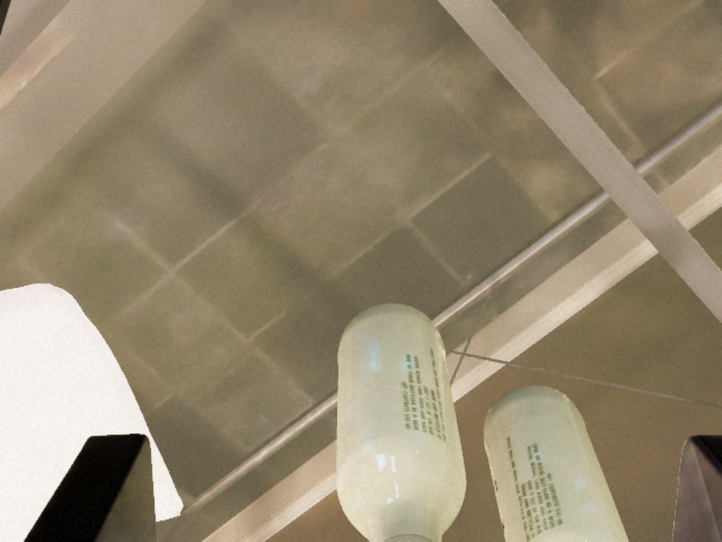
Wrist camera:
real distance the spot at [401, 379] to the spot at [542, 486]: 3.0 in
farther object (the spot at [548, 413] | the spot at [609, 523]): the spot at [548, 413]
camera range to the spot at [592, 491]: 13.9 in
